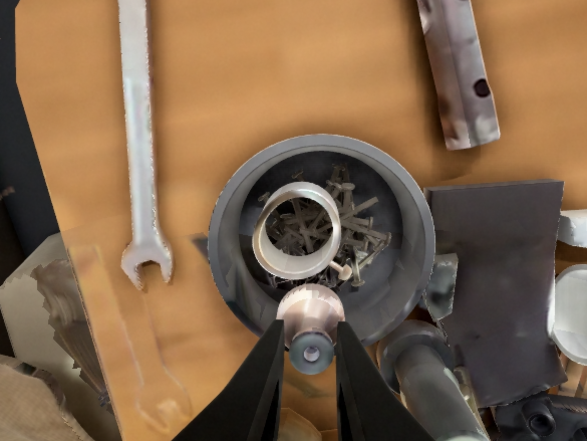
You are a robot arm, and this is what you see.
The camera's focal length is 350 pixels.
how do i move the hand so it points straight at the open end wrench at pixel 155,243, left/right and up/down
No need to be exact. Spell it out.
left by six centimetres, up by one centimetre
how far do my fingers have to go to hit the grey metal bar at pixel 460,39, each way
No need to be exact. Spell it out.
right by five centimetres, up by eight centimetres, forward by five centimetres
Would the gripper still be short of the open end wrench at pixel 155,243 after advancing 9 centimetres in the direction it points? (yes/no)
no
